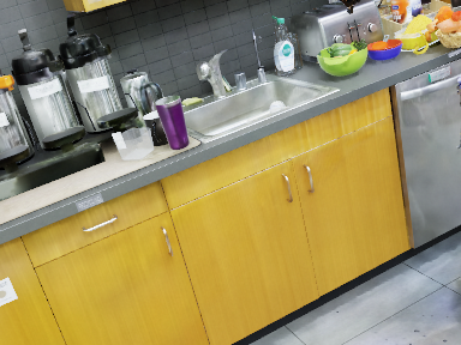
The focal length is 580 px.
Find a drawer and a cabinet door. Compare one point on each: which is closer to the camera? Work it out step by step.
Drawer: at (132, 206), depth ~ 178.4 cm
Cabinet door: at (255, 261), depth ~ 203.8 cm
Comparison: 178.4 < 203.8
Closer to the camera: drawer
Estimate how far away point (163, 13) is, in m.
2.266
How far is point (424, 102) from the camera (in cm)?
215.4
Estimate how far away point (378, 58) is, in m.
2.238
